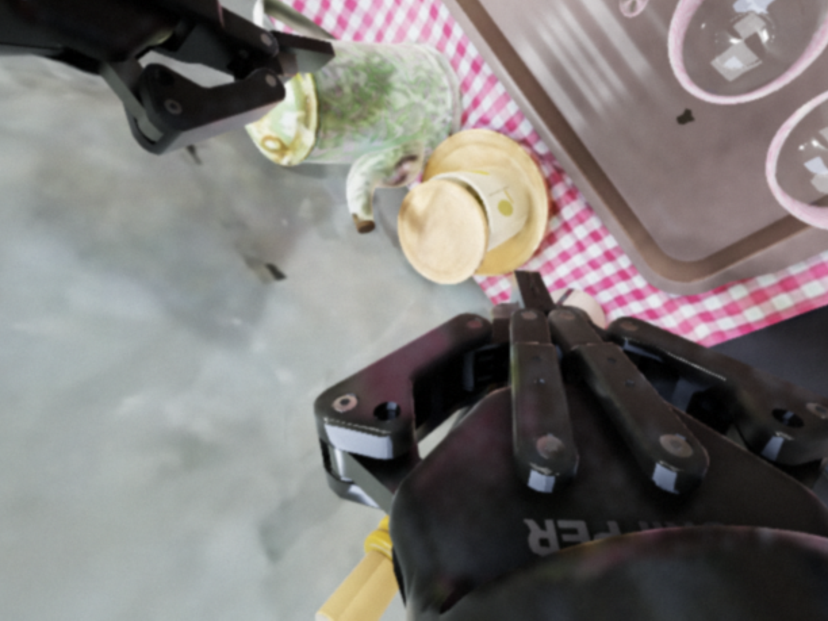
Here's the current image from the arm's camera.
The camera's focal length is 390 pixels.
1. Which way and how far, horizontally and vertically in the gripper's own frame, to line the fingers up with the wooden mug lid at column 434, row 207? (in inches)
Left: 2.0 inches, down: 0.5 inches
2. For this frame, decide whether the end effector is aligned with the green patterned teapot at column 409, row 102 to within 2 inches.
No
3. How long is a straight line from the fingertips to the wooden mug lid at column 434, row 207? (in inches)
About 8.1 inches
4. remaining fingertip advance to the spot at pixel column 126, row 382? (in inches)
About 1.1 inches
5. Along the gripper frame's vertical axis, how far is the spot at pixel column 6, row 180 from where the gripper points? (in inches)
Up: 1.2 inches
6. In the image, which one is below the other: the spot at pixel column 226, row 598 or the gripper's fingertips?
The spot at pixel column 226, row 598
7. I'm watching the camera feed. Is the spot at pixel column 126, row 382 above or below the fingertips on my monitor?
Below
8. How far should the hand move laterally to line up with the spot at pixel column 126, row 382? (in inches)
Left: 8.8 inches
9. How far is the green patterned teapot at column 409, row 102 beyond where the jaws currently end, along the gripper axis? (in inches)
About 10.1 inches
